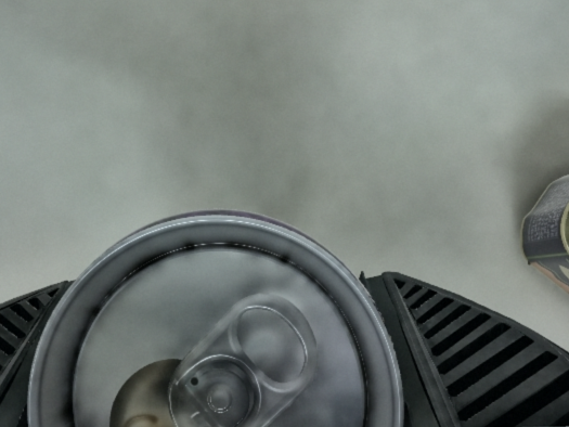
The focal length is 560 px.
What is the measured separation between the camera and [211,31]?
0.285 metres

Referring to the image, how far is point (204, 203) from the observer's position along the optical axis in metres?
0.277

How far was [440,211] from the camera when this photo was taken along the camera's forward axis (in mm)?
282

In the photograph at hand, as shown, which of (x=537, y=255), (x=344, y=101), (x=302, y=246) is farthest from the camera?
(x=344, y=101)

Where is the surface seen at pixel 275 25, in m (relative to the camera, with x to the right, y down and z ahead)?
(-0.004, -0.095, 0.287)

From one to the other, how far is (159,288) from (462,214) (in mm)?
226

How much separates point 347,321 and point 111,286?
0.120ft

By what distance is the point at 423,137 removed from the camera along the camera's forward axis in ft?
0.936

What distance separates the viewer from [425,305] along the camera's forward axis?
0.113 metres

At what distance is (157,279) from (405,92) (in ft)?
0.751

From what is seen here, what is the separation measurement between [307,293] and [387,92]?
0.219 meters

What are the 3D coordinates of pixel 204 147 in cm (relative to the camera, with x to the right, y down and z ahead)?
(-4.0, -3.2, 28.0)

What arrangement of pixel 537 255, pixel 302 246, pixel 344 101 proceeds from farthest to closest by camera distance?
pixel 344 101 > pixel 537 255 > pixel 302 246

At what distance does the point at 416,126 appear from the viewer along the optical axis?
11.25 inches

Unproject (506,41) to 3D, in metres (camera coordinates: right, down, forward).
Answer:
(0.115, -0.089, 0.292)

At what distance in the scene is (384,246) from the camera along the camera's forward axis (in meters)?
0.279

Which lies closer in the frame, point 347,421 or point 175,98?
point 347,421

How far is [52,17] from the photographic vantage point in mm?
282

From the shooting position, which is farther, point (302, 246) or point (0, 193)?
point (0, 193)

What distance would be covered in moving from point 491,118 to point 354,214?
8.6cm

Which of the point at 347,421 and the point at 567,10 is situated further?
the point at 567,10

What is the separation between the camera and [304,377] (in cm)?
8.3
